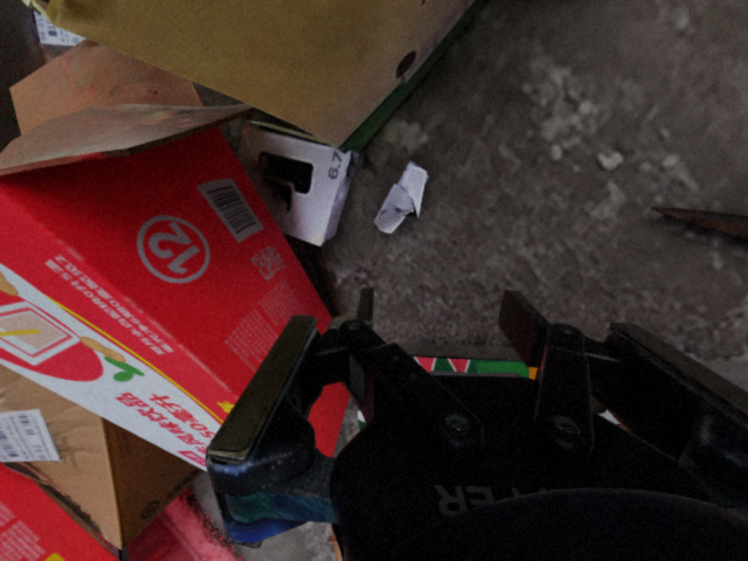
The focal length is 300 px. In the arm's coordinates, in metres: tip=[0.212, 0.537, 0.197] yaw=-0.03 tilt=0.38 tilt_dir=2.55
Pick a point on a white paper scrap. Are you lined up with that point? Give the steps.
White paper scrap: pixel (415, 180)
Spot straight below the gripper: (459, 260)
Error right in the image ~ -0.043 m
Error up in the image ~ 0.082 m
Image right, in the arm's axes = (cos(yaw), sin(yaw)) = (cos(-0.03), sin(-0.03)) = (1.000, -0.030)
Image up, in the arm's axes = (-sin(yaw), cos(yaw)) = (0.030, 1.000)
Move = error right * image right + error up * image up = -0.043 * (1.000, -0.030) + 0.082 * (0.030, 1.000) = (-0.041, 0.083) m
New position = tip + move = (0.212, 0.537) + (-0.041, 0.083) = (0.171, 0.620) m
Distance to move = sqrt((-0.041)**2 + 0.083**2) = 0.093 m
Lined up (within 0.02 m)? 0.093 >= 0.02, so no
